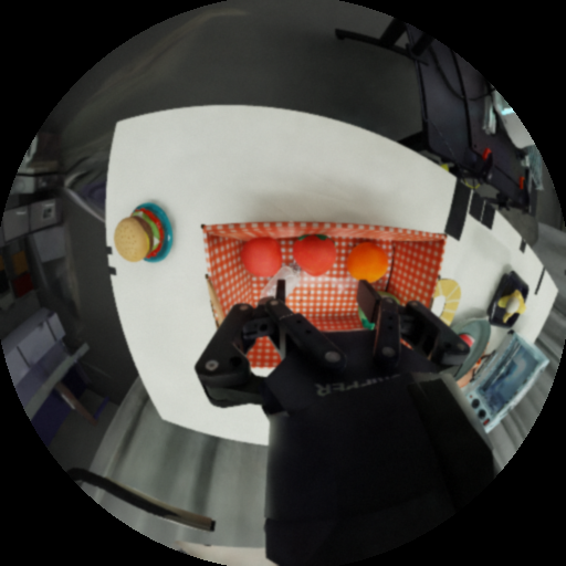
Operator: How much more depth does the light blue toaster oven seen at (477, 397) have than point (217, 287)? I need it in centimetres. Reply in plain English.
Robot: About 17.9 cm.
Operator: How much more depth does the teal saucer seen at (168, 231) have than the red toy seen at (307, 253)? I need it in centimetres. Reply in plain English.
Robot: About 4.1 cm.
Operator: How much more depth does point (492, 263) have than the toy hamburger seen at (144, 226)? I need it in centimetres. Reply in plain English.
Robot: About 5.0 cm.
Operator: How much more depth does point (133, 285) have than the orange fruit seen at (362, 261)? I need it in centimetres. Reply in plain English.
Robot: About 8.2 cm.
